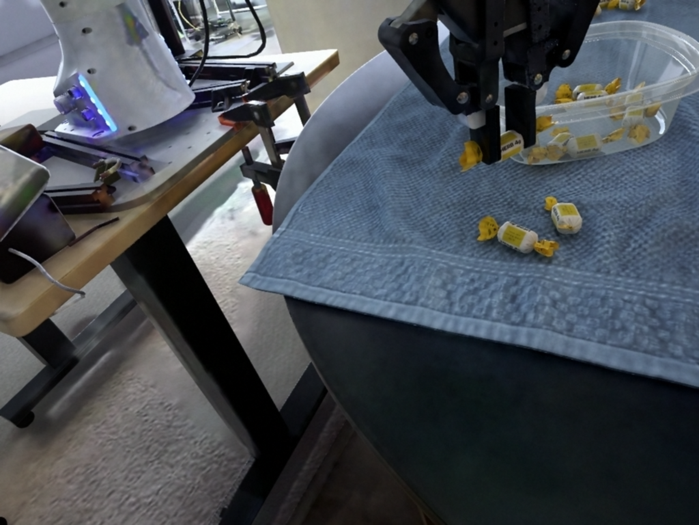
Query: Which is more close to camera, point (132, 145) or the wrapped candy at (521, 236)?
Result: wrapped candy at (521, 236)
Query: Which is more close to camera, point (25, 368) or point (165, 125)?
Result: point (165, 125)
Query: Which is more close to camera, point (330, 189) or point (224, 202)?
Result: point (330, 189)
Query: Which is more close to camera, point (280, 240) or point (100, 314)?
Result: point (280, 240)
